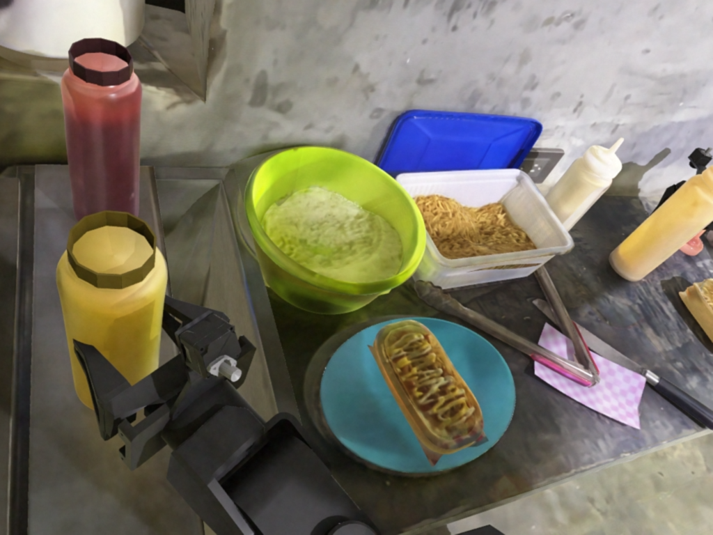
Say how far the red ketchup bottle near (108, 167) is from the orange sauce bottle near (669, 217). Roughly 0.832 m
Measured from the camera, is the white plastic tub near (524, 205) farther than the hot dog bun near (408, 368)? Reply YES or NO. YES
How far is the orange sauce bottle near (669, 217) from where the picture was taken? Roughly 0.908 m
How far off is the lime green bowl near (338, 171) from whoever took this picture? Roughly 0.820 m
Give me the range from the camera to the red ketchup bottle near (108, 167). Roughly 0.535 m
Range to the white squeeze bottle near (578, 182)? Roughly 0.849 m
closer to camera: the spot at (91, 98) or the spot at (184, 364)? The spot at (184, 364)
